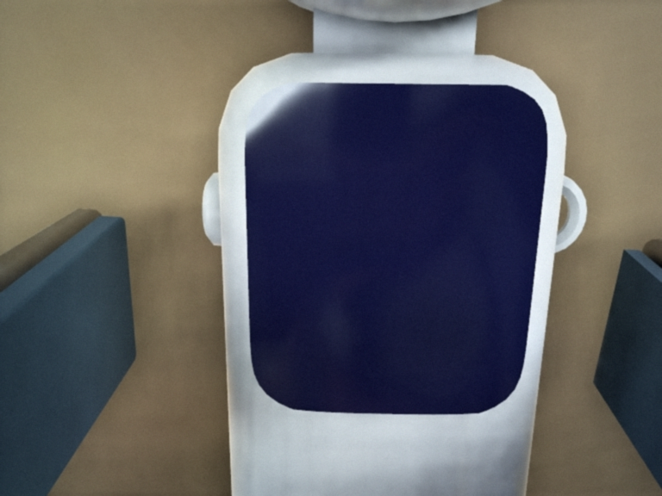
What forward distance along the gripper's pointing direction separates the fingertips from pixel 656,76 (centimetres)? Leave out the unit. 2.3
You're trying to reach pixel 28,176. Move left or right? left
Sideways distance, fingertips to pixel 656,76 (centimetres)? right by 4.4
how far ahead along the gripper direction is pixel 28,176
(in centimetres) Leave out the unit. 1.9
How far is pixel 28,176 displaced vertically from the end effector's aim, in the end effector frame (centimetres)? up by 1.2
Sideways, where's pixel 186,285 compared to the fingertips (centimetres)? left by 2.9
